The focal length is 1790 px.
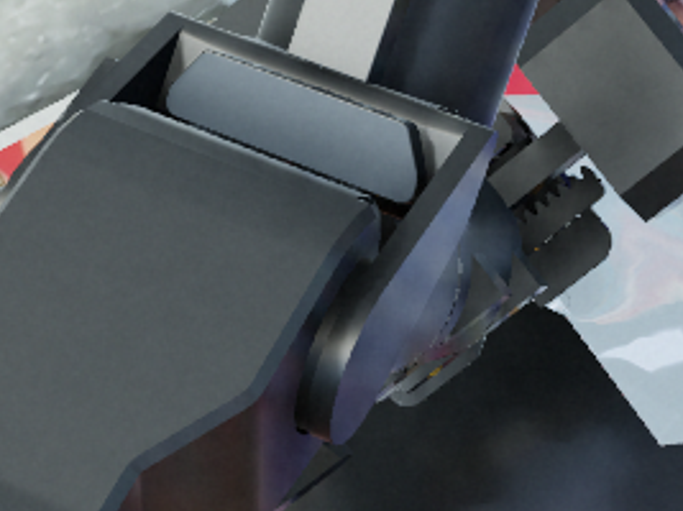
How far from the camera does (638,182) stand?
470 millimetres

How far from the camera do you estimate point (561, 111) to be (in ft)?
1.560

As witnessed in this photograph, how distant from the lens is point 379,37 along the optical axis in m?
0.365

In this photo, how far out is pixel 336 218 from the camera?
0.322 meters

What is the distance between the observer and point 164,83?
37.9 cm

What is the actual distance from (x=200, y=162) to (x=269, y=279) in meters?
0.031

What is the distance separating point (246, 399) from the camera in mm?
301

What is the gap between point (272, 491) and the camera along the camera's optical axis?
333 millimetres

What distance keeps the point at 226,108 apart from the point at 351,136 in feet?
0.091

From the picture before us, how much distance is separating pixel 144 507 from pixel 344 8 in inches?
4.64

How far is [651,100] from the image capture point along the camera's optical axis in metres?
0.468

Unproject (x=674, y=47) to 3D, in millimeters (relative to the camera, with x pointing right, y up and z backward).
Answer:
(87, 54, -467)

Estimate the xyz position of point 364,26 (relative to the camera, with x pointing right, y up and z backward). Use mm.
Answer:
(5, 47, -366)

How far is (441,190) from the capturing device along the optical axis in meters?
0.346

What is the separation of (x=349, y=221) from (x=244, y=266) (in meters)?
0.022

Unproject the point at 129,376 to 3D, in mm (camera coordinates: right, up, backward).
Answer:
(-36, -21, -303)
